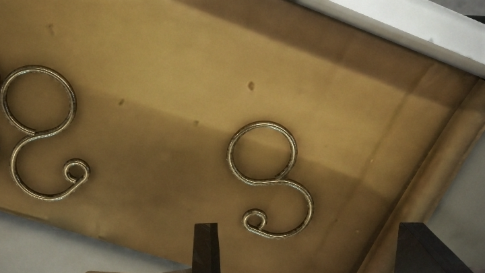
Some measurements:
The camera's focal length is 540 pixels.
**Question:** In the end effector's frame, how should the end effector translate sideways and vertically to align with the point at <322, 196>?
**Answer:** Right 3.1 centimetres, then down 2.5 centimetres

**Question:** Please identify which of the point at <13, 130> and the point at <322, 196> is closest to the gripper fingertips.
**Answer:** The point at <322, 196>

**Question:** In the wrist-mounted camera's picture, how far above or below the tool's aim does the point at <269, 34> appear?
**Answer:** Up 6.0 centimetres

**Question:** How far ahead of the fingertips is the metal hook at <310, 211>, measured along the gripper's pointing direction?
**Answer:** 10.8 centimetres

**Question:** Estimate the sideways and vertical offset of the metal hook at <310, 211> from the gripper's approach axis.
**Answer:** Right 2.4 centimetres, then down 3.2 centimetres

